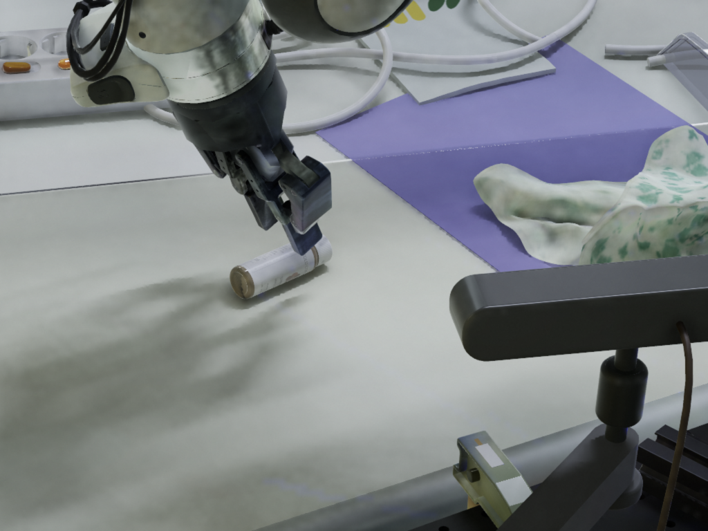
- nearest to cam (point (617,267)|the small bottle at (272,271)): Point (617,267).
- point (267,377) depth estimate: 176 cm.
- point (617,267) distance from the small bottle at (272,271): 55 cm.
- range to point (175,188): 196 cm.
- point (196,252) depth value: 188 cm.
- point (256,342) distance from lens: 179 cm.
